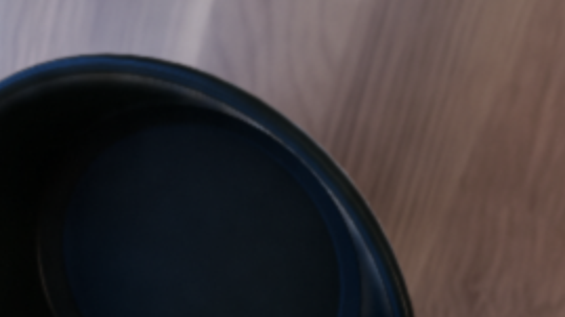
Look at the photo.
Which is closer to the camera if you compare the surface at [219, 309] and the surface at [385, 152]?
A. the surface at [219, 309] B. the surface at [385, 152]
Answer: A
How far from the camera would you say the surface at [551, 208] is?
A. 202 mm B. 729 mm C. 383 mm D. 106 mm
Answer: A
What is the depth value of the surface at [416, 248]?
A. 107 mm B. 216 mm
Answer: B
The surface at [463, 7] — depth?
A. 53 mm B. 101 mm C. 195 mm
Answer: C
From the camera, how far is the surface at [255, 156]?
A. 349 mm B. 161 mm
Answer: B
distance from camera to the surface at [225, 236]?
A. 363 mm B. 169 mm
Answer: B
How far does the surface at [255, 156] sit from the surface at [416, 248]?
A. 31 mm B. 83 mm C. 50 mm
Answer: B
